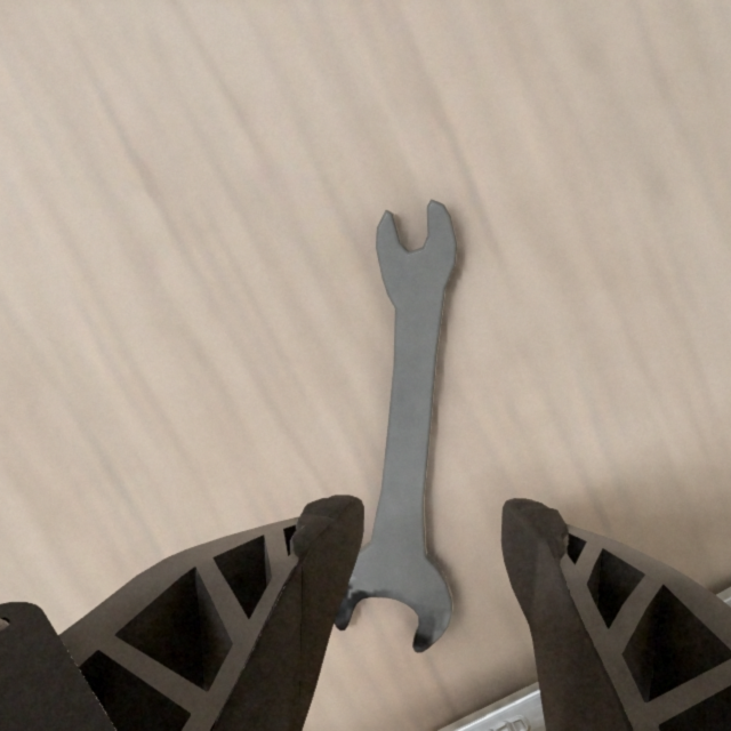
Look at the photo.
[request] The grey open end wrench near 384,555 — depth?
A) 168 mm B) 248 mm
[reply] A
[request] To get the tool pointing straight at the spot at 555,408, which way do I go and by how much?
A) 28 mm to the right, 11 mm up B) 28 mm to the left, 11 mm up
[reply] A
[request] Tell me the up/down offset of the grey open end wrench near 384,555 relative to the end effector's line of sight in the wrist image.
A) 27 mm up B) 27 mm down
[reply] B
[request] gripper has to go left to reach the grey open end wrench near 384,555?
A) Yes B) No
[reply] A
[request] In the approach direction, what's the distance between the fingertips and the spot at 555,408?
A) 31 mm B) 46 mm
[reply] B
